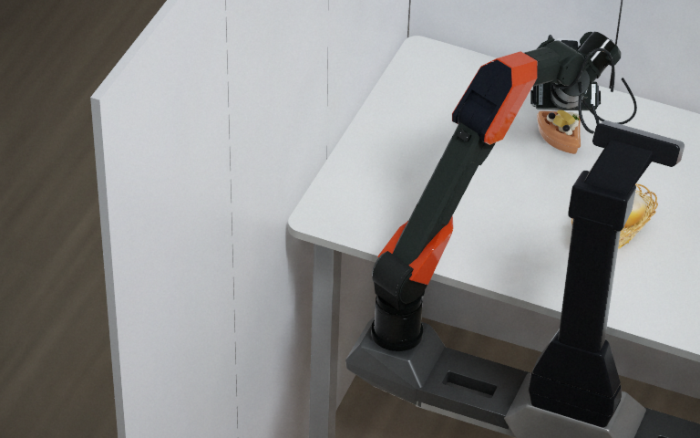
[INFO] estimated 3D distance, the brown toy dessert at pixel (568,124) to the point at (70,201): 1.4 m
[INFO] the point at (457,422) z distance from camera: 4.8 m
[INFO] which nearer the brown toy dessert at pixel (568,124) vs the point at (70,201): the brown toy dessert at pixel (568,124)
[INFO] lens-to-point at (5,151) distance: 5.4 m
